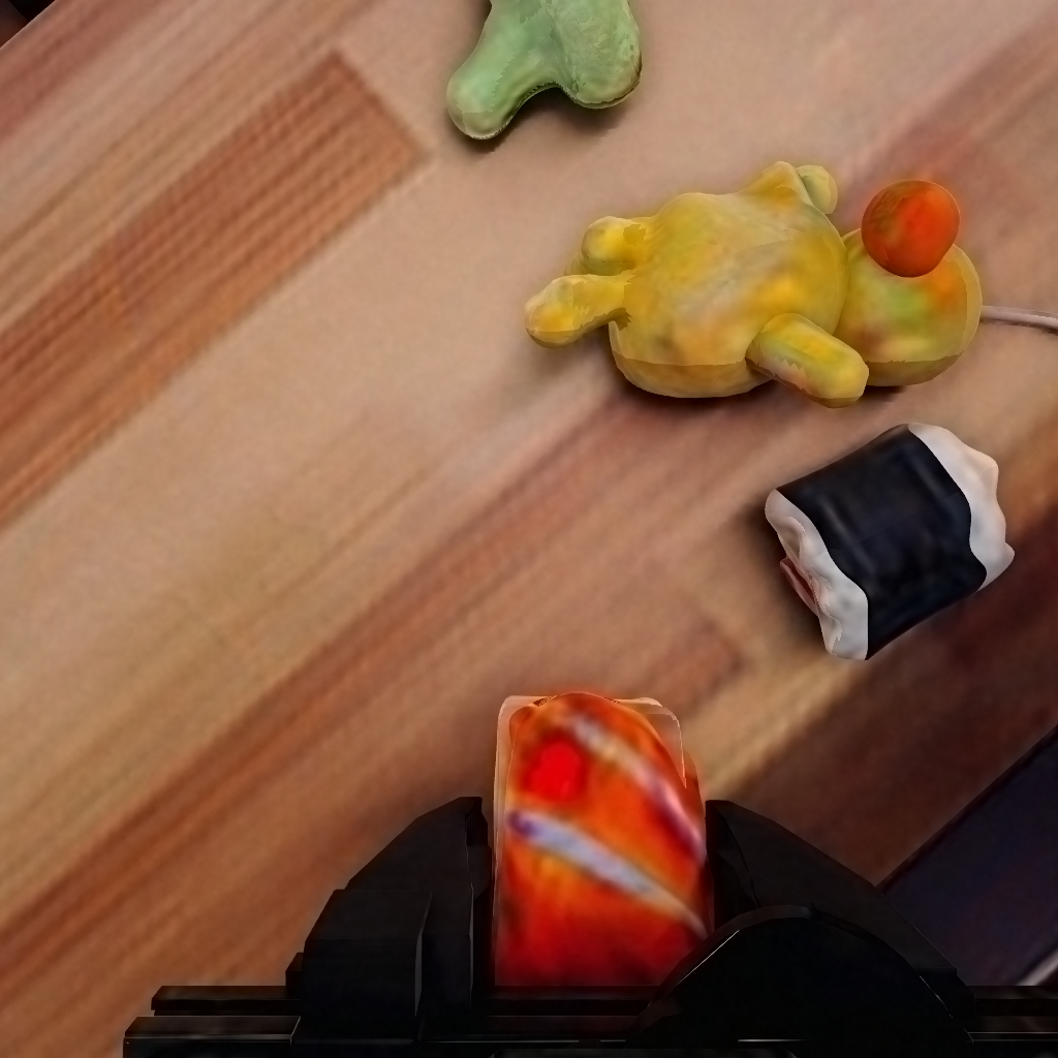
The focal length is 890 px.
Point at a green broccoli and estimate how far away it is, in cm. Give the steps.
Location: (599, 61)
Endpoints: (457, 69), (641, 69)
Apparent span = 641 - 457 = 184 px
Physical span ≈ 3.5 cm
Depth = focal length * physical span / apparent span = 890 * 3.5 / 184 = 16.9 cm
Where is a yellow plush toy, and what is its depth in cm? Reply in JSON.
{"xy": [828, 297], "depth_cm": 15.2}
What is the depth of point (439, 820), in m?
0.13
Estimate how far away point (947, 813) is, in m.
0.18
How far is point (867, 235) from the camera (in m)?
0.15
